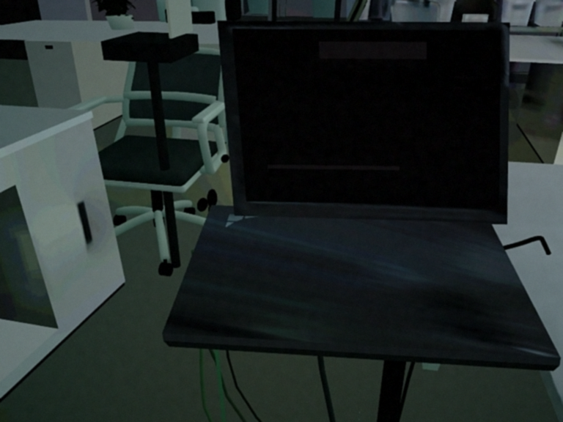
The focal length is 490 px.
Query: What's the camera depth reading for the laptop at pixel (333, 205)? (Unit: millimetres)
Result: 667 millimetres
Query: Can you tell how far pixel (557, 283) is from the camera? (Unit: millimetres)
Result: 842 millimetres
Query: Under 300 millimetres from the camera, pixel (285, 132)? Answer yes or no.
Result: No
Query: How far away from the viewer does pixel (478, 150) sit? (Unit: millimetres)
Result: 633 millimetres
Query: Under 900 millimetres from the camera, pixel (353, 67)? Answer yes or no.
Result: Yes
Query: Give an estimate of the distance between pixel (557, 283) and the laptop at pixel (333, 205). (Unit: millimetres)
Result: 460 millimetres
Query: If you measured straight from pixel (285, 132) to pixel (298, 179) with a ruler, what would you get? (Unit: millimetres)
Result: 66 millimetres
